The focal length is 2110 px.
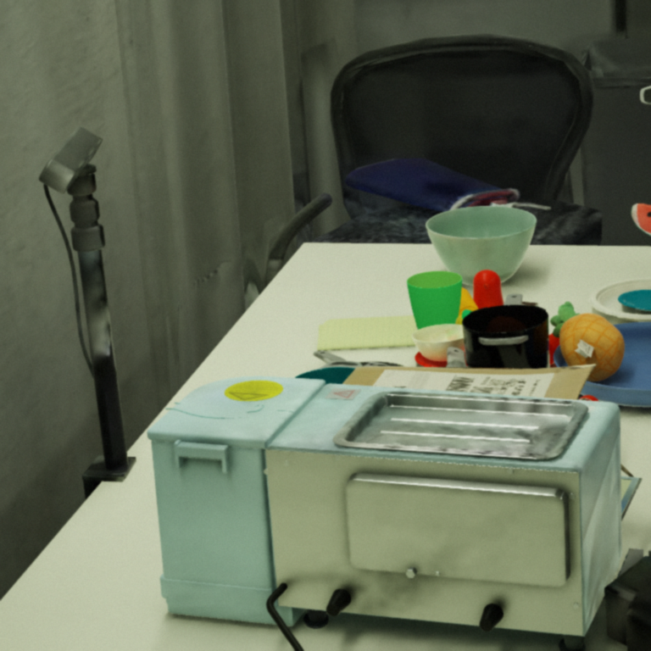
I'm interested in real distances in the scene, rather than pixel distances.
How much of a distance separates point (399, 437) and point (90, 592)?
0.407 meters

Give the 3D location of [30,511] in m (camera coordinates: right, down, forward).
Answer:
(-0.416, 0.263, 2.984)

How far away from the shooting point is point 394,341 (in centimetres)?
292.7

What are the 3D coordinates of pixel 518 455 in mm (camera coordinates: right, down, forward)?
(183, 123, 2005)

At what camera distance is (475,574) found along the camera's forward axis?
2.036 metres

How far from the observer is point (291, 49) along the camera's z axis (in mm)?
4239

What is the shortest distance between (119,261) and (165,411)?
23.21 inches

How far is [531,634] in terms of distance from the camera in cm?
210.9

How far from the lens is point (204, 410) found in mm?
2173

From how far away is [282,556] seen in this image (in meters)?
2.120

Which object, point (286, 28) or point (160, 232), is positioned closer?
point (160, 232)

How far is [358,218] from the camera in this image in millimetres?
3902

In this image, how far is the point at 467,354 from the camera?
2751 mm

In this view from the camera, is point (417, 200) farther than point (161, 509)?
Yes

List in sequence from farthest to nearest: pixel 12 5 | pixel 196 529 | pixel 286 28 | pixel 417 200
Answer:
pixel 286 28 → pixel 417 200 → pixel 12 5 → pixel 196 529

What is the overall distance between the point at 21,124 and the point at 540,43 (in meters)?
1.373

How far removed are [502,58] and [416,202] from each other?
39.2cm
